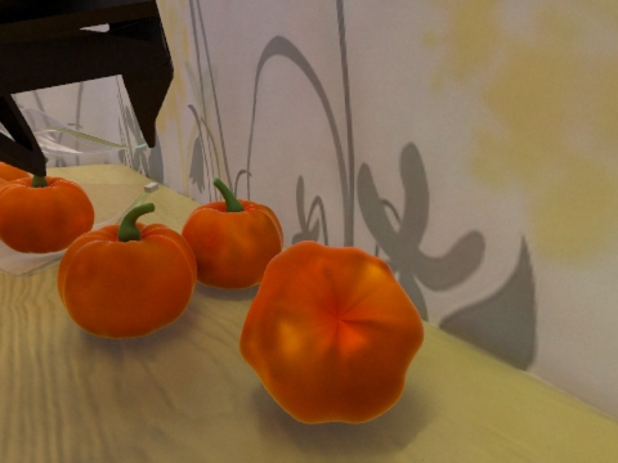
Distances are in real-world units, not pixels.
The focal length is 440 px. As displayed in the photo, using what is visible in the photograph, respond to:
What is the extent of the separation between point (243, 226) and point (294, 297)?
5.54 inches

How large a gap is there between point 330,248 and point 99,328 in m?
0.145

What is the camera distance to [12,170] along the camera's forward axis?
47.7cm

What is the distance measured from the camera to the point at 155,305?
252 millimetres

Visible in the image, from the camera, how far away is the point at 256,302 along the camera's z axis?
19.7 cm

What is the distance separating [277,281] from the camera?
0.194 metres

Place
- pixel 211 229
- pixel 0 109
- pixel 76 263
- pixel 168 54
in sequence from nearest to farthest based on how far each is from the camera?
pixel 168 54 → pixel 0 109 → pixel 76 263 → pixel 211 229

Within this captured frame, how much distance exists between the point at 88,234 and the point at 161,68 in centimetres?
14.1

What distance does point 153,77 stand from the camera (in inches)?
6.93

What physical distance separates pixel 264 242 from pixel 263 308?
0.451ft

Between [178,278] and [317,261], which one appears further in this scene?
[178,278]

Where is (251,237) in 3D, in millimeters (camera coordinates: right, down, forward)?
(-41, 5, 317)

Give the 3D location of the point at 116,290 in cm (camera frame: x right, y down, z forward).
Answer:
(-10.6, 3.3, 24.1)

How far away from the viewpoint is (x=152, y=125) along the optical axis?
217 millimetres

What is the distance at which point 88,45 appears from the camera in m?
0.160

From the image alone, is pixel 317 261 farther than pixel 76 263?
No

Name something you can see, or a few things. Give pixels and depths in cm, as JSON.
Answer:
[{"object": "orange pumpkin", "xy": [140, 274], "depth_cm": 24.6}]

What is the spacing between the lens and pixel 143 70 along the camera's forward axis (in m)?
0.172
